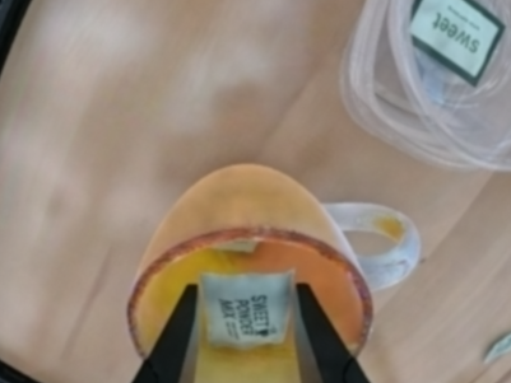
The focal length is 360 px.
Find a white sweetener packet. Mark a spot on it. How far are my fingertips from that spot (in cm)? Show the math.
Where the fingertips would meet: at (246, 290), depth ≈ 12.4 cm
White sweetener packet: at (254, 304), depth ≈ 12.2 cm
Ahead = object depth - fingertip depth = 12.2 - 12.4 = -0.2 cm
Right of the fingertips ≈ 0.3 cm
Down from the fingertips ≈ 0.5 cm
Distance = sqrt(ahead^2 + right^2 + down^2) = sqrt((-0.2)^2 + 0.3^2 + 0.5^2) = 0.6 cm
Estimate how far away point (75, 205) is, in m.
0.21
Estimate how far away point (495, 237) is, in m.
0.22
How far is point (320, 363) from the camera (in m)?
0.09
